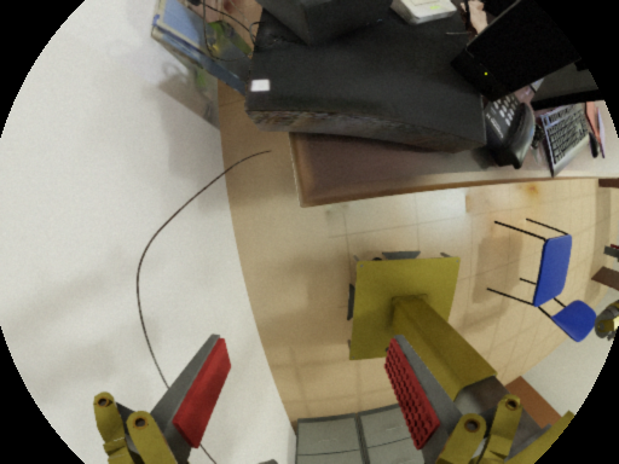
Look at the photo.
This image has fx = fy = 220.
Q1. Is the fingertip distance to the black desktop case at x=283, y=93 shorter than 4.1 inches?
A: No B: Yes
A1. A: No

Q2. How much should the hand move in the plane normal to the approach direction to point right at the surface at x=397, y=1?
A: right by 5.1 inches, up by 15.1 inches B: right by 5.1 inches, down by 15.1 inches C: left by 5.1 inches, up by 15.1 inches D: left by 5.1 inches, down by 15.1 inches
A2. A: right by 5.1 inches, up by 15.1 inches

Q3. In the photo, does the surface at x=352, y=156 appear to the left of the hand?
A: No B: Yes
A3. A: No

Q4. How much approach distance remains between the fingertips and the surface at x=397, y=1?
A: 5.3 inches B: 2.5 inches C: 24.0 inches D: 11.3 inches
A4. A: 5.3 inches

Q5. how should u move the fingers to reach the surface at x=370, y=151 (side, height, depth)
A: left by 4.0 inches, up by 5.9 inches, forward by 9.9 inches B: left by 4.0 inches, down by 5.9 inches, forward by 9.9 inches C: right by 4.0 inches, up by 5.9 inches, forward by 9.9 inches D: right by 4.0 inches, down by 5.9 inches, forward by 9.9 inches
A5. C: right by 4.0 inches, up by 5.9 inches, forward by 9.9 inches

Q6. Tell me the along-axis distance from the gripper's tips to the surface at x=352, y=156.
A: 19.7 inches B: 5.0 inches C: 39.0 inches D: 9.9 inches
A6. D: 9.9 inches

